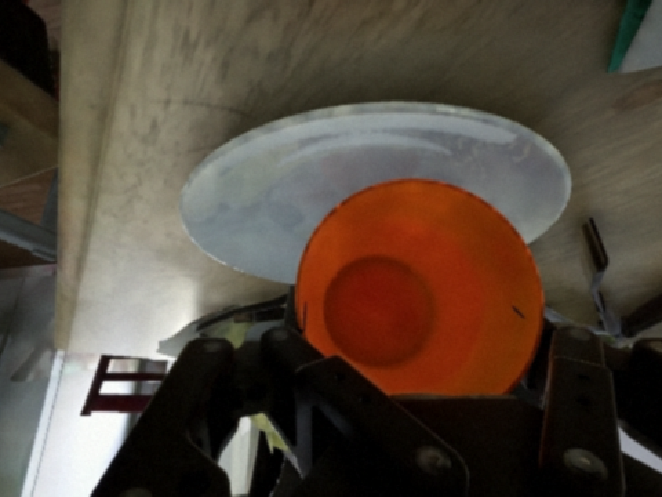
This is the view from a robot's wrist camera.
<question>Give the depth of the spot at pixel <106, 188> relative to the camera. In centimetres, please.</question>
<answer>around 19.2 cm</answer>
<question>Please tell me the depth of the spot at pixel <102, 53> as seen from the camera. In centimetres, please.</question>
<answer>around 12.5 cm</answer>
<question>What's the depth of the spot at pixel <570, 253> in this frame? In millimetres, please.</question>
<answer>around 279 mm</answer>
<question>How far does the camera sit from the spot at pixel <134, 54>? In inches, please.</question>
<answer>around 4.8 in</answer>
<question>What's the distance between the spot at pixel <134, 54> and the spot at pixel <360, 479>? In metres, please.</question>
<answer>around 0.129 m</answer>
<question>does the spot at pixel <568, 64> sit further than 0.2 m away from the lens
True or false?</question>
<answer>false</answer>
